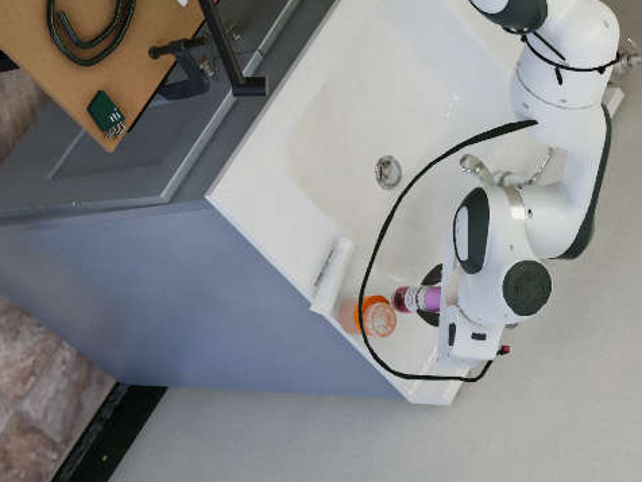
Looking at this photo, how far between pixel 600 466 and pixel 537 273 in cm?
28.8

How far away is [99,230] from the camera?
2860 mm

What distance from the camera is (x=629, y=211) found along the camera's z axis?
277.6 centimetres

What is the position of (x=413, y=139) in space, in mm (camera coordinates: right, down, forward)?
(148, -162, 2972)

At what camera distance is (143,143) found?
9.353 feet

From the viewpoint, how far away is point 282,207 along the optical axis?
8.653 feet

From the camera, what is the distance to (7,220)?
9.967ft

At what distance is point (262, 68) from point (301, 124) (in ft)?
0.368

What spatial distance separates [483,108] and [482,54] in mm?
108

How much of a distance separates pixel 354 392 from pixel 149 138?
19.96 inches

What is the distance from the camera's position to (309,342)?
2819mm

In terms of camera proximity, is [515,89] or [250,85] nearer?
[250,85]

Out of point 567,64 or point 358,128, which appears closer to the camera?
point 567,64

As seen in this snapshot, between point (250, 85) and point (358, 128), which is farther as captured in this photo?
point (358, 128)

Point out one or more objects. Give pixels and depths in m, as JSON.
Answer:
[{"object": "white bottle", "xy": [412, 295], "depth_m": 2.661}, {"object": "round coral-pink container", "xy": [374, 317], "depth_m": 2.632}, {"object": "white tube", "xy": [324, 295], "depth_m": 2.660}]

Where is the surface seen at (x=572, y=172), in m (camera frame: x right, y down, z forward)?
(0.321, -0.088, 2.362)

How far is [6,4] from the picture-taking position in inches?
96.33

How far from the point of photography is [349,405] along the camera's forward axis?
291.7cm
